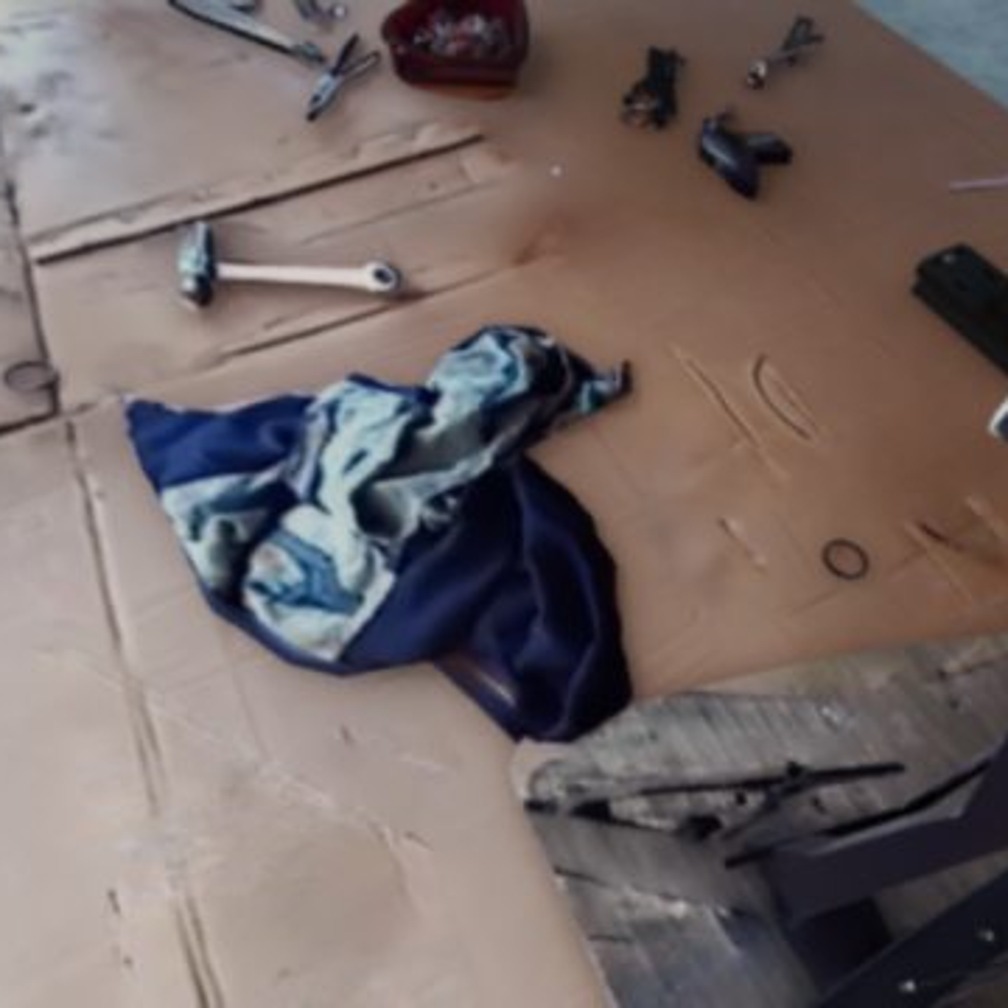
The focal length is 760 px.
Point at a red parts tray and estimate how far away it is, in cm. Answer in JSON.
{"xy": [455, 68], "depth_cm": 83.5}
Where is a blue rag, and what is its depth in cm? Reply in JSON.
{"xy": [494, 581], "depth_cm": 49.7}
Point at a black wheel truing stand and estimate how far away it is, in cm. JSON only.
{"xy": [824, 889], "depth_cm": 37.9}
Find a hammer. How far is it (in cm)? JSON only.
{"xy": [197, 256], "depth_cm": 66.0}
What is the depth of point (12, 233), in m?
0.69
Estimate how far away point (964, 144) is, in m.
0.90
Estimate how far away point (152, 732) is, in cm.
47.5
